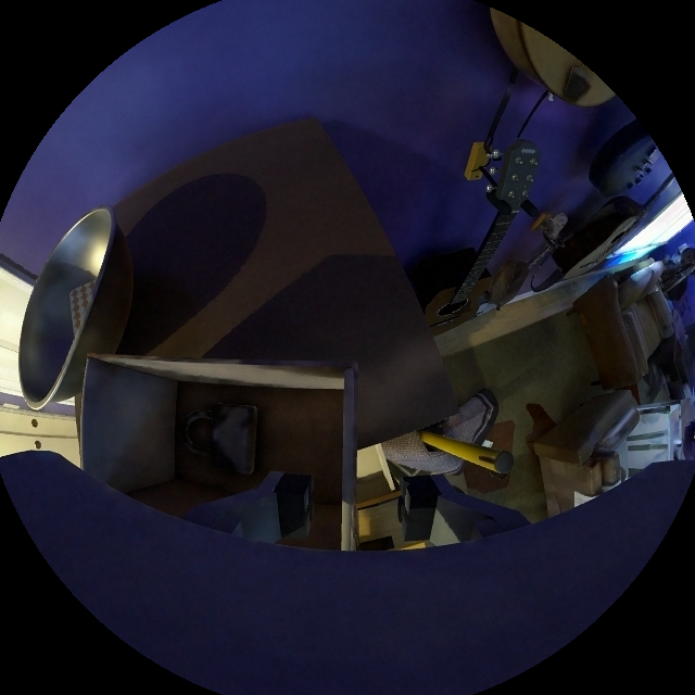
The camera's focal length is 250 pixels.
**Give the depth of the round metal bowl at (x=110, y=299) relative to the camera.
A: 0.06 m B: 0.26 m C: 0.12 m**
C: 0.12 m

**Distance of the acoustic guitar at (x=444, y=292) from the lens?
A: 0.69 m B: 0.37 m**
A: 0.69 m

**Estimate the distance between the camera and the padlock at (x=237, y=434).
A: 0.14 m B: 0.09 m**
A: 0.14 m

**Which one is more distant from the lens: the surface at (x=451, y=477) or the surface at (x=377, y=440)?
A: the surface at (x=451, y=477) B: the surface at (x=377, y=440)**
A: the surface at (x=451, y=477)

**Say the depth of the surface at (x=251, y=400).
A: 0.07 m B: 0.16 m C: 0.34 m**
B: 0.16 m

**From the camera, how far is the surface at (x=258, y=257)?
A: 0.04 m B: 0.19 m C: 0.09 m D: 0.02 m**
B: 0.19 m

